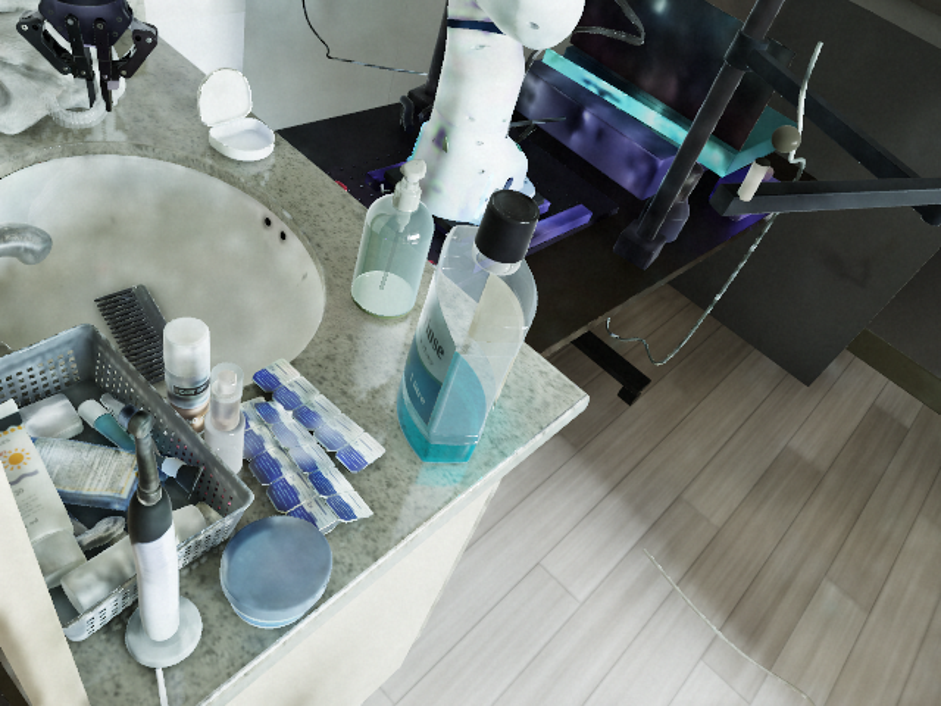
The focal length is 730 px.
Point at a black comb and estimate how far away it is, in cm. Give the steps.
Position in the image: (149, 334)
Endpoints: (123, 342), (164, 320)
Apparent span = sqrt((164 - 123)^2 + (342 - 320)^2) = 47 px
True span: about 5.3 cm
Depth = focal length * true span / apparent span = 730 * 5.3 / 47 = 82.3 cm
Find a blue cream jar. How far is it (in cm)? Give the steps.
Position in the image: (275, 568)
Endpoints: (234, 610), (315, 528)
Apparent span = sqrt((315 - 234)^2 + (610 - 528)^2) = 115 px
True span: about 8.1 cm
Depth = focal length * true span / apparent span = 730 * 8.1 / 115 = 51.4 cm
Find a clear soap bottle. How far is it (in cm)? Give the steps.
Position in the image: (378, 293)
Endpoints: (358, 250), (424, 265)
Apparent span = sqrt((424 - 358)^2 + (265 - 250)^2) = 68 px
True span: about 7.0 cm
Depth = focal length * true span / apparent span = 730 * 7.0 / 68 = 75.1 cm
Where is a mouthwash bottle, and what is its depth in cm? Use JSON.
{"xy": [496, 302], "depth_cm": 56.4}
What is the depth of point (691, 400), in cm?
208.6
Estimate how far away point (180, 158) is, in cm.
92.1
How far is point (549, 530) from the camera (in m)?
1.663
